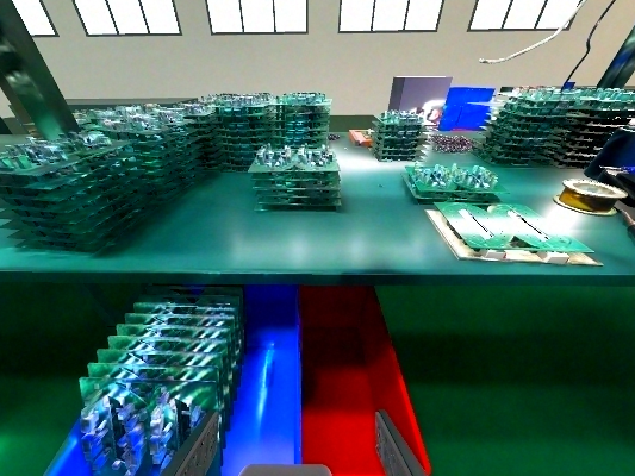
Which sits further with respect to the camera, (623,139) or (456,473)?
(456,473)

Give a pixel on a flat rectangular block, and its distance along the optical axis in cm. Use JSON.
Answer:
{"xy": [465, 251], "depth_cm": 39.1}

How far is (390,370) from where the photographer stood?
57.9cm

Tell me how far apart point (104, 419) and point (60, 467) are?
56 mm

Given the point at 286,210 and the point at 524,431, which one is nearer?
the point at 286,210

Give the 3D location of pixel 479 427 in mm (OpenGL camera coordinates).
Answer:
(565, -670, -849)

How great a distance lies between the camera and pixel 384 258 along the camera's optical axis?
0.376 m

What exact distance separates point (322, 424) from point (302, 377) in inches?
5.18

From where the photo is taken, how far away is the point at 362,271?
0.350 m

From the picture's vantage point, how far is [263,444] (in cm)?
34.0

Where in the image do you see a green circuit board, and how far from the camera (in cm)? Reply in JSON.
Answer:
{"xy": [560, 243], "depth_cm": 38.3}

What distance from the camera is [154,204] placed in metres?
0.501

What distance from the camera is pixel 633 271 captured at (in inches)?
14.53

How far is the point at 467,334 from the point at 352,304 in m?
0.717

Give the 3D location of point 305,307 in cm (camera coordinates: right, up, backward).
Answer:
(-4.7, -24.7, -81.7)

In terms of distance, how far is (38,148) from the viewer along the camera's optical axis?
0.332 meters

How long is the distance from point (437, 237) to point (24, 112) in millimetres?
1393

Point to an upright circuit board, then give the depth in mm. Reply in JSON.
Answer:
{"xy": [141, 459], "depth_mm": 291}

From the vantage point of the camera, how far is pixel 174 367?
0.295m

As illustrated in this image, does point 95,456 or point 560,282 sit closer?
point 95,456

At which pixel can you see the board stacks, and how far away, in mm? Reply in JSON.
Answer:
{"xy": [55, 205], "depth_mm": 332}
